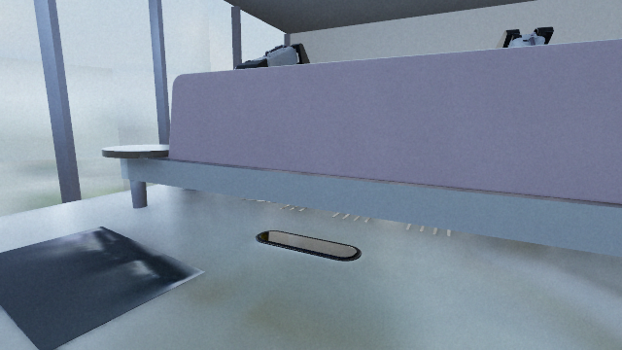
- Give an estimate of the distance between the round side tray at pixel (130, 154) and the black mat at pixel (52, 315).
- About 366 millimetres.
- How far away from the viewer does the round side tray at pixel (130, 154) sit?
- About 629 millimetres.
- I want to know how far the black mat at pixel (52, 315) is from the camera.
- About 340 millimetres.
- Looking at this photo, what's the depth of the point at (365, 243)?
- About 561 millimetres.
- Is the point at (29, 268) farther from the camera than the point at (467, 344)?
- Yes.
